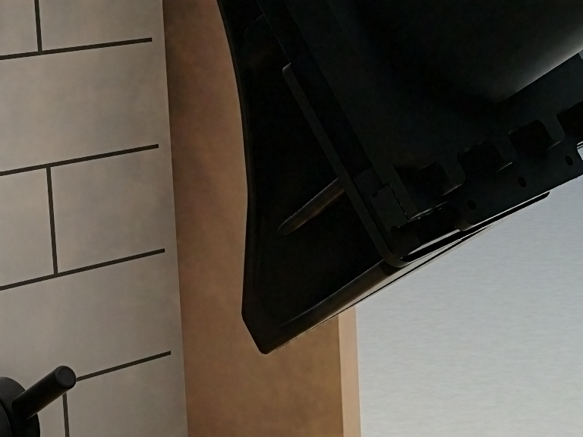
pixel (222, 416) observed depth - 0.657 m
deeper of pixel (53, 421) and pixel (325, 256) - pixel (53, 421)
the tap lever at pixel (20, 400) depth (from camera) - 0.558 m
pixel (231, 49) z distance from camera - 0.431 m
